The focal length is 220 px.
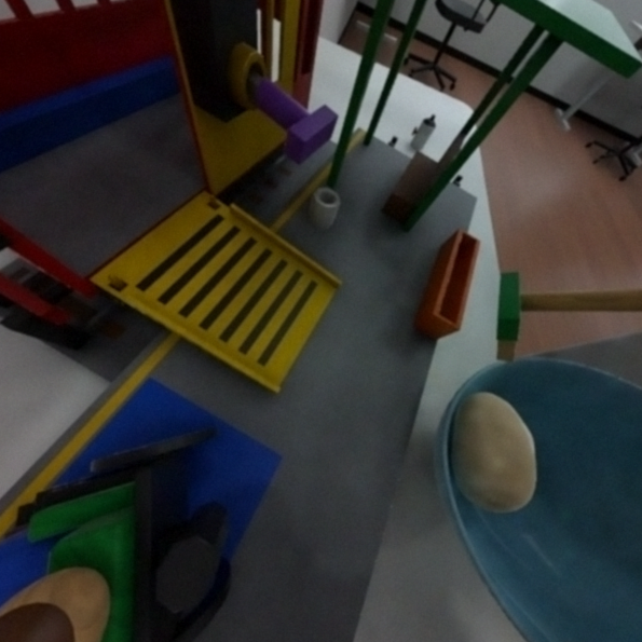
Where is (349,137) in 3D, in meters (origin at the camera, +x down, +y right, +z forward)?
(-0.154, 0.022, 0.185)

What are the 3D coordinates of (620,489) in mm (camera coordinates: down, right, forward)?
(113, 200, 149)

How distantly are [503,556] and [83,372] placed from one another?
314 mm

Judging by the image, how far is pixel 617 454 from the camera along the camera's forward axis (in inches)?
6.01

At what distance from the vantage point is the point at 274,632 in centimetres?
9.8

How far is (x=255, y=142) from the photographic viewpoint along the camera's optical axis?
0.174 m

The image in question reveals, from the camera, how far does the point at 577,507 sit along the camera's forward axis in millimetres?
156

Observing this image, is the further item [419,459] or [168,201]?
[419,459]

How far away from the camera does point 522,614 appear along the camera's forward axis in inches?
4.36

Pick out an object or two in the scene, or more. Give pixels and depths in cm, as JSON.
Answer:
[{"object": "ramp", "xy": [271, 310], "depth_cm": 15.0}, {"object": "purple t-shaped toy", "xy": [273, 103], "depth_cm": 10.7}, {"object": "wheelchair", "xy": [130, 557], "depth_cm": 5.5}, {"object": "broom", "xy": [506, 345], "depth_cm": 11.2}]

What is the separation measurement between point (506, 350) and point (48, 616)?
16.8cm

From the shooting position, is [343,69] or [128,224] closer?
[128,224]

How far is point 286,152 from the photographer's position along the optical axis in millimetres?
109

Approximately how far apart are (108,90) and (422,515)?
1.297ft

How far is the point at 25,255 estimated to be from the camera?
87 millimetres

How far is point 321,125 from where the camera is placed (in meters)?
0.109

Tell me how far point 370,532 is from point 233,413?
10.4 centimetres

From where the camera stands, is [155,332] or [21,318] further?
[155,332]
